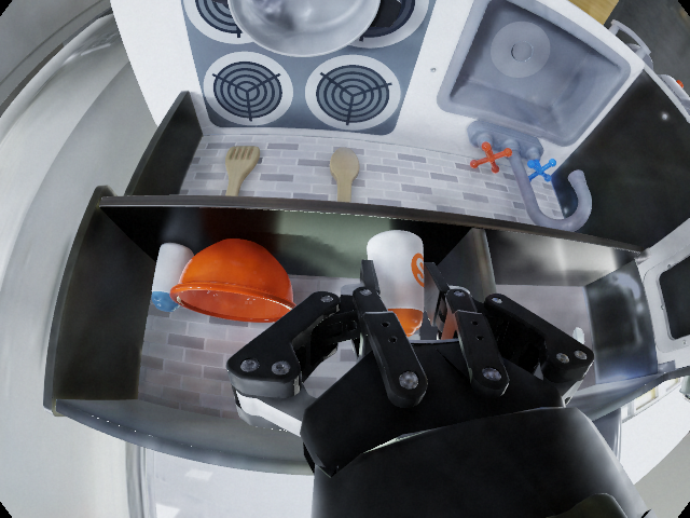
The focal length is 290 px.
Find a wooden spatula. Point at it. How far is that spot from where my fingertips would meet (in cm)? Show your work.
Where the fingertips would meet: pixel (396, 275), depth ≈ 17.2 cm
Wooden spatula: pixel (339, 165), depth ≈ 35.4 cm
Ahead = object depth - fingertip depth = 35.4 - 17.2 = 18.2 cm
Right of the fingertips ≈ -3.8 cm
Down from the fingertips ≈ -12.7 cm
Straight-line distance = √(ahead² + right² + down²) = √(18.2² + (-3.8)² + (-12.7)²) = 22.5 cm
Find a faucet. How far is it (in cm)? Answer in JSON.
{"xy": [566, 223], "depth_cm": 26.2}
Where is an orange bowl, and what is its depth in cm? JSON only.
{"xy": [252, 285], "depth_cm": 19.0}
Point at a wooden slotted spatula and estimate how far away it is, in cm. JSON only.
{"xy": [238, 169], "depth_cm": 33.6}
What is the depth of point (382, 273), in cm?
15.9
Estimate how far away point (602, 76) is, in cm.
23.3
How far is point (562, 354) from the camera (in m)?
0.082
